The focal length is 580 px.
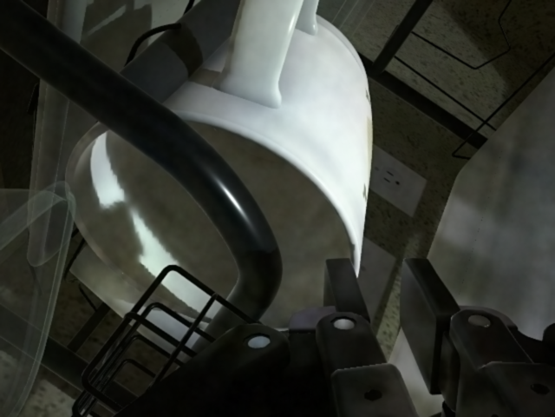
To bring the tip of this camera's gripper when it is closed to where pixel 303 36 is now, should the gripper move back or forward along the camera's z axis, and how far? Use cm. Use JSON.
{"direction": "forward", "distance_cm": 3.9}

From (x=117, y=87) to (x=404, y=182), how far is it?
50.7 centimetres

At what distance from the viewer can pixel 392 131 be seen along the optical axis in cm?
67.4

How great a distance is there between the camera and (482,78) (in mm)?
842

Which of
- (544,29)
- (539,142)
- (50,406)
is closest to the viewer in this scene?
(50,406)

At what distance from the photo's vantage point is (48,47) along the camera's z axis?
5.95 inches

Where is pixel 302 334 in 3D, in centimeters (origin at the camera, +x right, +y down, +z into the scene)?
(0.6, 2.9, 13.1)

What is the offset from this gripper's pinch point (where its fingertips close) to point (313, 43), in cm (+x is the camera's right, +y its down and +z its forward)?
(-1.5, -8.5, 3.9)

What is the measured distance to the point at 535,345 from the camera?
12.5cm

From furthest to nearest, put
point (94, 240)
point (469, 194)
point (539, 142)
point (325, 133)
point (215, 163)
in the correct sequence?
point (469, 194) → point (539, 142) → point (94, 240) → point (325, 133) → point (215, 163)

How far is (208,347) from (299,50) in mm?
121

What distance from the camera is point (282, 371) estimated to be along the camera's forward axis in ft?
0.384

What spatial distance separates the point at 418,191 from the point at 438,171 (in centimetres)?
5.4

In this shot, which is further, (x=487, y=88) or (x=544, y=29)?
(x=544, y=29)

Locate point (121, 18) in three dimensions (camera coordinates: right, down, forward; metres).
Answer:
(-0.070, -0.085, 0.260)

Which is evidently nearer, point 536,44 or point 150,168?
point 150,168

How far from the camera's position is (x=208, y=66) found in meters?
0.184

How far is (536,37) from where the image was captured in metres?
0.903

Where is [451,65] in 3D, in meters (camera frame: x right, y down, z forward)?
(0.249, -0.204, 0.827)

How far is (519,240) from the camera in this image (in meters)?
0.324

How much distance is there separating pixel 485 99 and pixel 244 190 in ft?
2.383

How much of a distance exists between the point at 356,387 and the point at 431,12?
0.903m

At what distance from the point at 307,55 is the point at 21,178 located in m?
0.217

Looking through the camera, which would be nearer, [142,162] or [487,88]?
[142,162]

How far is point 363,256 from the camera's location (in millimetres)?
538

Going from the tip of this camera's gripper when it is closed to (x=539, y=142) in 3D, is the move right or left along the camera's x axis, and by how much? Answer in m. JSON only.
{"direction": "right", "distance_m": 0.152}

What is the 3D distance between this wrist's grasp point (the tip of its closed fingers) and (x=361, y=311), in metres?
0.037
